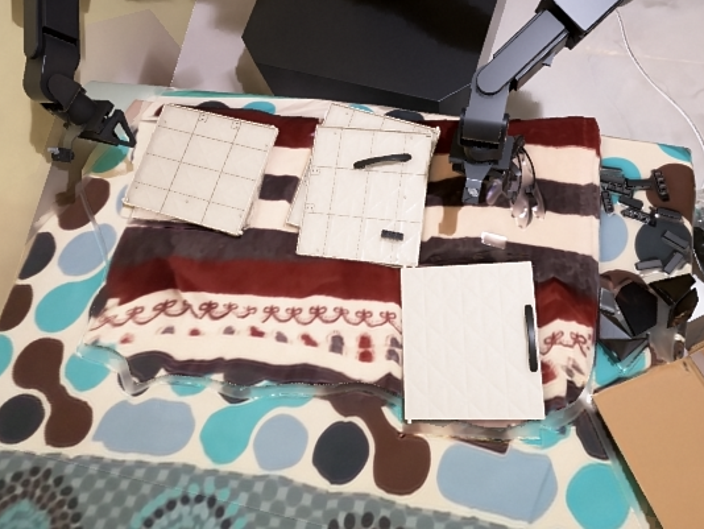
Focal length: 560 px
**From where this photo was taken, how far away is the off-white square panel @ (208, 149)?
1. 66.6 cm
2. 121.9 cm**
2

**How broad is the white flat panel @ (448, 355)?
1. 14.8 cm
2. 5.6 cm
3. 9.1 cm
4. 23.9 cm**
4

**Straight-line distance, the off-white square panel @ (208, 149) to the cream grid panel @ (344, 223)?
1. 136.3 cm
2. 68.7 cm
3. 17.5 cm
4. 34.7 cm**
4

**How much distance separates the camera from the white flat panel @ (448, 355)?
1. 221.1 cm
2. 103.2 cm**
2

